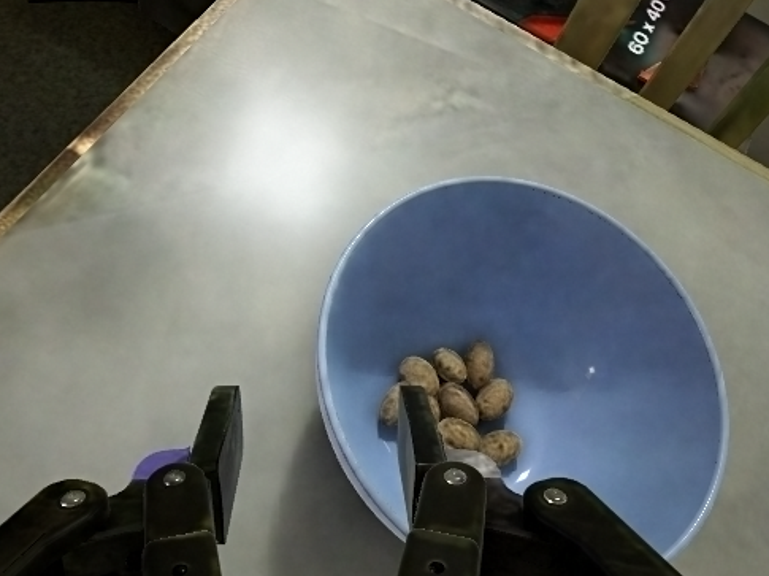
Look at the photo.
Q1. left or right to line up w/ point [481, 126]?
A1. right

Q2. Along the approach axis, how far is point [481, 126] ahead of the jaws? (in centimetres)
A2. 21.9 cm

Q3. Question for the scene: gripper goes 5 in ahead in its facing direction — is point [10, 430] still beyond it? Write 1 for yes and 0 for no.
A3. 0

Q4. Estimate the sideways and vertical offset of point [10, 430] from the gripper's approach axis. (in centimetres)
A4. left by 12.3 cm; down by 4.9 cm

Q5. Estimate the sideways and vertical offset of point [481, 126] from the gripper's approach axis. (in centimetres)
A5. right by 8.8 cm; up by 5.1 cm

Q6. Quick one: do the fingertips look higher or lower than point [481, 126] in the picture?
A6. lower

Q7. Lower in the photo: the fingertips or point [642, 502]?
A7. point [642, 502]

